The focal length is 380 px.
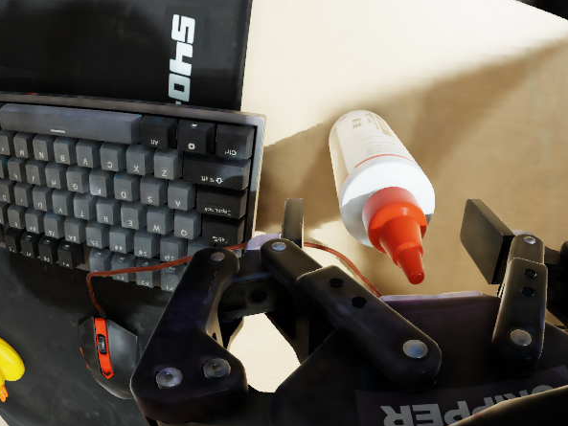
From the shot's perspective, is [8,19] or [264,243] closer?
[264,243]

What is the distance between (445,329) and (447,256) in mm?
219

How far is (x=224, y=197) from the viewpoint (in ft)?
0.75

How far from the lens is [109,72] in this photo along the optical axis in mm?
228

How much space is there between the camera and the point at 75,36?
0.22m

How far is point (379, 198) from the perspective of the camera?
141 mm

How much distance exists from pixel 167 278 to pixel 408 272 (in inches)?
7.22

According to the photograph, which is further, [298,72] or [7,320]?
[7,320]

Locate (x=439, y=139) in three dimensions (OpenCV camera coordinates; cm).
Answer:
(10.5, -4.9, 24.0)

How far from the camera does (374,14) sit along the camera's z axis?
206mm

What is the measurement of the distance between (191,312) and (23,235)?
24.6 cm

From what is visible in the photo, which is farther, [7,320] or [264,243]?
[7,320]

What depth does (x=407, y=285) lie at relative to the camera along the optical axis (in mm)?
298

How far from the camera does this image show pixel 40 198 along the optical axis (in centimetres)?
23.7

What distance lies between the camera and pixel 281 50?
220mm

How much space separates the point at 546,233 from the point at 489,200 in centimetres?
7.2

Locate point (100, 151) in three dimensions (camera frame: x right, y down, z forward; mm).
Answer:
(-116, -37, 219)

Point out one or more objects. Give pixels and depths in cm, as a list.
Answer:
- yellow rubber duck [11, 363]: 36.7 cm
- white glue bottle [375, 147]: 16.3 cm
- cable [187, 257]: 22.7 cm
